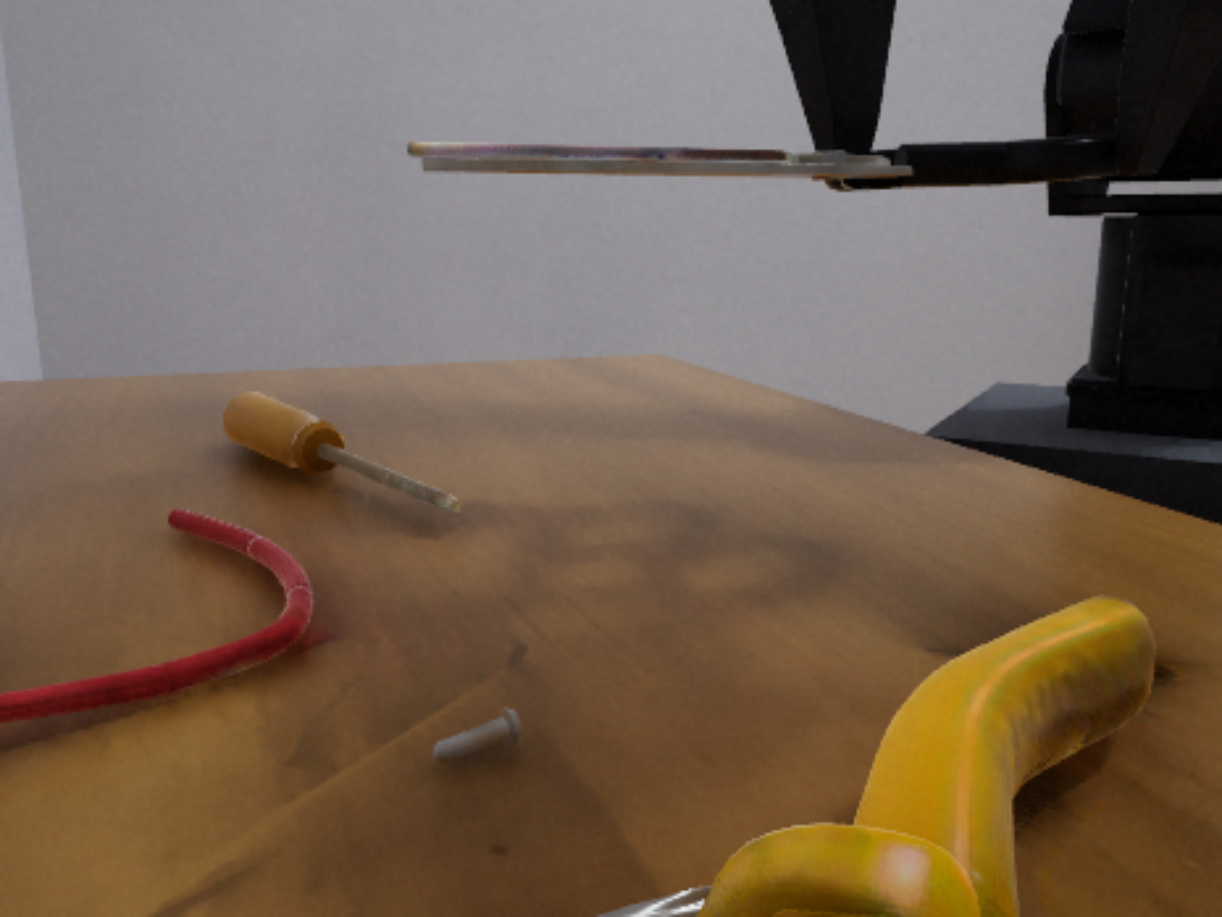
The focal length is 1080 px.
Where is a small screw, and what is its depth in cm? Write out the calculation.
Position in the image: (455, 744)
Edge pixels: (436, 744), (519, 723)
Apparent span = √((519 − 436)² + (744 − 723)²) = 86 px
True span ≈ 1.1 cm
Distance = focal length × true span / apparent span = 1080 × 1.1 / 86 = 13.8 cm
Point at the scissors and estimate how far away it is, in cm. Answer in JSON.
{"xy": [986, 156], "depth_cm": 19.9}
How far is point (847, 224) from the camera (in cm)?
198.9
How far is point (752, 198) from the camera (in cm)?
191.5
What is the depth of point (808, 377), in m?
2.03
